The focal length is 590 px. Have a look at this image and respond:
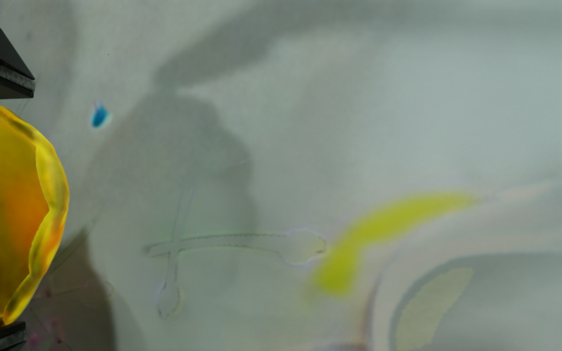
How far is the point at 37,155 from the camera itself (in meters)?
0.146

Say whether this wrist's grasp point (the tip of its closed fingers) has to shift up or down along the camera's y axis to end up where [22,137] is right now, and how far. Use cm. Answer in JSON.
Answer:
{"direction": "up", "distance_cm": 2.0}

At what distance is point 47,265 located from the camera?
14.8cm

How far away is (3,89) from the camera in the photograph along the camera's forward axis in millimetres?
148

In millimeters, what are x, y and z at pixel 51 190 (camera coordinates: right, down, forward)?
(-56, 4, 143)

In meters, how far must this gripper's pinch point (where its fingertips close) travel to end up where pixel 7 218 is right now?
0.010

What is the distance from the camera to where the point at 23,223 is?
17.1cm

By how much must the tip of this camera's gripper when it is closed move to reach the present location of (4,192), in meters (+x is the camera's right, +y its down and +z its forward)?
(-0.002, -0.004, 0.010)

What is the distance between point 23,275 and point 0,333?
0.064 feet

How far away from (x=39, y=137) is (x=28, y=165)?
23 mm

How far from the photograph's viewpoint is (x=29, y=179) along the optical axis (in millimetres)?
170

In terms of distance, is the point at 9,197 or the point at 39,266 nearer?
the point at 39,266

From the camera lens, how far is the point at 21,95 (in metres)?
0.154

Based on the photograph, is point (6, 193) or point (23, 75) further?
point (6, 193)

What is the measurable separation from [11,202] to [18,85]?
0.041 metres

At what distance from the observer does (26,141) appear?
0.164 m

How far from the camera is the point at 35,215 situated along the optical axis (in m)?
0.168

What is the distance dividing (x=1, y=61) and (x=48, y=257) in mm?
49

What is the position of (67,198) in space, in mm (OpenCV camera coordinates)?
(-54, 6, 150)

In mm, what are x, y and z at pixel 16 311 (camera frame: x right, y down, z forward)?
(-65, 33, 145)

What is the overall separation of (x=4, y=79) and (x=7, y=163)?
0.036 m

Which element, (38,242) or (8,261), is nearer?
(38,242)

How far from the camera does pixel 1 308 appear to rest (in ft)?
0.516

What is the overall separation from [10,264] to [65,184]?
3.7cm
